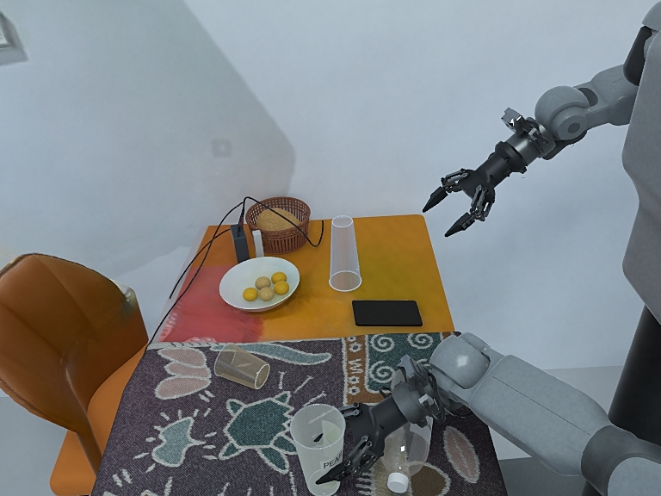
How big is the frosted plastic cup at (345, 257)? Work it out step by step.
Real size ≈ 18.9 cm
Edges: (345, 215), (345, 291)
Apparent size = 291 - 215 = 76 px
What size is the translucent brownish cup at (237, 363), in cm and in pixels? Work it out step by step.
Real size ≈ 10.9 cm
Edges: (216, 356), (268, 374)
Apparent size = √((268 - 216)² + (374 - 356)²) = 55 px
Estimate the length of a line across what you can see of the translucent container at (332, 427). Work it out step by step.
Real size ≈ 7.1 cm
Edges: (296, 449), (342, 449)
Apparent size = 342 - 296 = 46 px
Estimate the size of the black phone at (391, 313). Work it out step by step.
Real size ≈ 15.0 cm
Edges: (352, 313), (419, 313)
Apparent size = 419 - 352 = 67 px
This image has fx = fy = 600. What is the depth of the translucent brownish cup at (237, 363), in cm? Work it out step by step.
Depth = focal length × real size / apparent size = 600 × 10.9 / 55 = 118.9 cm
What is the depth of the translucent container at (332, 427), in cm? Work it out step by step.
Depth = focal length × real size / apparent size = 600 × 7.1 / 46 = 92.6 cm
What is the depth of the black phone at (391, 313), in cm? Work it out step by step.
Depth = focal length × real size / apparent size = 600 × 15.0 / 67 = 134.3 cm
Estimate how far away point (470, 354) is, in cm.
86.2
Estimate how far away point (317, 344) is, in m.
1.256
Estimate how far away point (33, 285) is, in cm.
137.1
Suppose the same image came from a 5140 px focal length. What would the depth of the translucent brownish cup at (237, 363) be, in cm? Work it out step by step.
Depth = focal length × real size / apparent size = 5140 × 10.9 / 55 = 1018.7 cm
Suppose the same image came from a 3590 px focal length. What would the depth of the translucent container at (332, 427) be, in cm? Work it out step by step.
Depth = focal length × real size / apparent size = 3590 × 7.1 / 46 = 554.1 cm
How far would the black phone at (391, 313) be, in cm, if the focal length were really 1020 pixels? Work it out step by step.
Depth = focal length × real size / apparent size = 1020 × 15.0 / 67 = 228.4 cm
